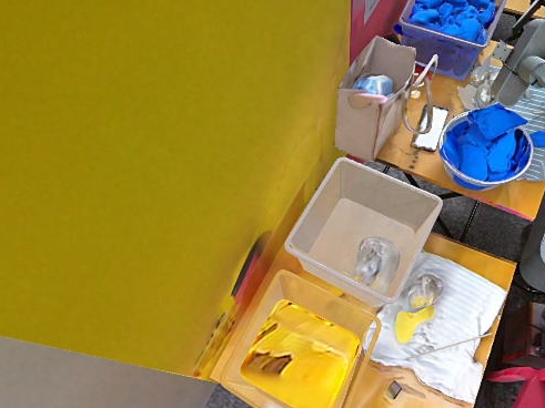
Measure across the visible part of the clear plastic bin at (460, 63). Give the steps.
Actual size ≈ 26.8 cm
Edges: (408, 0), (491, 35)
Apparent size = √((491 − 408)² + (35 − 0)²) = 90 px
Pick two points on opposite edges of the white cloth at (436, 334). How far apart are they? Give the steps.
Actual size ≈ 31.2 cm
Edges: (417, 375), (468, 269)
Apparent size = √((468 − 417)² + (375 − 269)²) = 118 px
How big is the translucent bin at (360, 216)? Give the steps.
Actual size ≈ 29.5 cm
Edges: (308, 203), (418, 257)
Apparent size = √((418 − 308)² + (257 − 203)²) = 123 px
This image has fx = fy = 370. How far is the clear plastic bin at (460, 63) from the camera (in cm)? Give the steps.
Distance from the camera = focal length × actual size ÷ apparent size = 370 × 26.8 ÷ 90 = 110.2 cm
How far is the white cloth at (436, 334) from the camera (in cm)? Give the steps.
Distance from the camera = focal length × actual size ÷ apparent size = 370 × 31.2 ÷ 118 = 97.8 cm
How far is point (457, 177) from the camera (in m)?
0.975
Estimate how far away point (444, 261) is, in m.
1.004
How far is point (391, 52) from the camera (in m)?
0.986
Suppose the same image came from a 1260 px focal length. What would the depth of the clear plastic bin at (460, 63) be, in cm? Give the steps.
Distance from the camera = focal length × actual size ÷ apparent size = 1260 × 26.8 ÷ 90 = 375.2 cm
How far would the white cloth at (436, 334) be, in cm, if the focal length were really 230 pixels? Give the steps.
Distance from the camera = focal length × actual size ÷ apparent size = 230 × 31.2 ÷ 118 = 60.8 cm
